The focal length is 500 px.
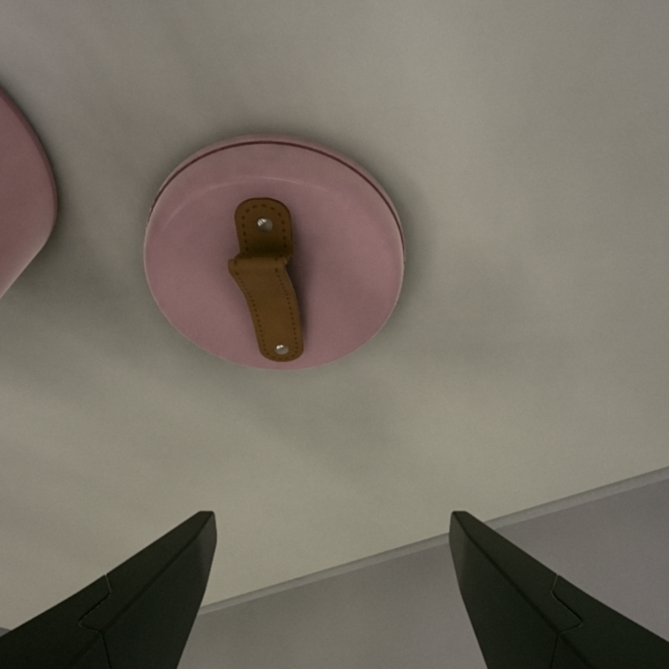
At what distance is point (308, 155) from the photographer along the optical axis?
0.177 m

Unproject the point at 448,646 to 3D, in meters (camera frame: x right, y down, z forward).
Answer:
(0.095, 0.258, 0.413)

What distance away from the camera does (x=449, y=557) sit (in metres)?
0.456

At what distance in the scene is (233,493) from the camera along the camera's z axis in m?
0.371

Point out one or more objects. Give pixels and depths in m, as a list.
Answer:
- pink lid [214, 246]: 0.191 m

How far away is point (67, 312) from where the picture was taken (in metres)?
0.244

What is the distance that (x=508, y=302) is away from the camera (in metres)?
0.241

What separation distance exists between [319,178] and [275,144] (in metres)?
0.022

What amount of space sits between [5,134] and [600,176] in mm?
216

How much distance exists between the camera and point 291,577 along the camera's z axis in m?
0.489

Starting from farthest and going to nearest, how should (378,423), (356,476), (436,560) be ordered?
(436,560), (356,476), (378,423)

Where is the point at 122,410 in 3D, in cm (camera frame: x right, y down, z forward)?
(-12.7, 4.5, 29.9)

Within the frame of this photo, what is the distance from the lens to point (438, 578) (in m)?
0.452

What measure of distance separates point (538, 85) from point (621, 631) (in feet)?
0.539

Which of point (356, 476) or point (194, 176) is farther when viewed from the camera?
point (356, 476)

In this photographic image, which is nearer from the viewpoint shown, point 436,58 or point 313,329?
point 436,58

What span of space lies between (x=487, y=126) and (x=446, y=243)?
0.051 m

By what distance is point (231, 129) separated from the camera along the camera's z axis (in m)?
0.182
